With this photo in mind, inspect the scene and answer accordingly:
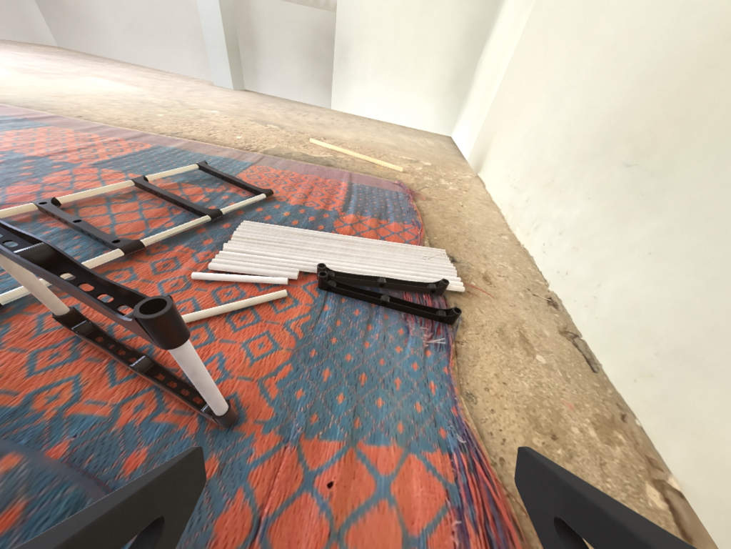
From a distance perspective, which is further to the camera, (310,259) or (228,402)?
(310,259)

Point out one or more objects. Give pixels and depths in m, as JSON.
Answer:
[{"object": "black crossbar", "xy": [400, 304], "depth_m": 0.459}, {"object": "short white rod", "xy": [218, 277], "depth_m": 0.439}, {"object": "long white rod", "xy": [421, 261], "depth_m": 0.604}]

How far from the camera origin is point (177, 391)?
0.293 metres

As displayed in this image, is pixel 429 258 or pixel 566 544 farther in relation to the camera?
pixel 429 258

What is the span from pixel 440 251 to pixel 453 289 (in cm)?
16.0

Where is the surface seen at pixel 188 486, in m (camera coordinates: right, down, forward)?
(-0.051, 0.061, 0.065)

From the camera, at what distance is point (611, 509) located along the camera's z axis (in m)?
0.046

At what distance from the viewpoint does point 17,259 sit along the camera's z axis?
173mm

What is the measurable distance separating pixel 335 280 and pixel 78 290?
13.70 inches

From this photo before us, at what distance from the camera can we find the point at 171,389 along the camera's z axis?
0.965 feet

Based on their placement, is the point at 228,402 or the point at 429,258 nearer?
the point at 228,402

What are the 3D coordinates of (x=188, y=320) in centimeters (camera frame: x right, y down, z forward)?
(-28.8, 7.5, 36.4)

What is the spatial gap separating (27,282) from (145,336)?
0.940 feet

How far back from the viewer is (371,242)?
0.630 metres

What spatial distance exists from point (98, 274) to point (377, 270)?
44.3 centimetres

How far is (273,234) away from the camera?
0.578 meters

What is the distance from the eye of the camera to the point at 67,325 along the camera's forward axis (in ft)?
1.042

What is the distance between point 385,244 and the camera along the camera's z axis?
0.634 m
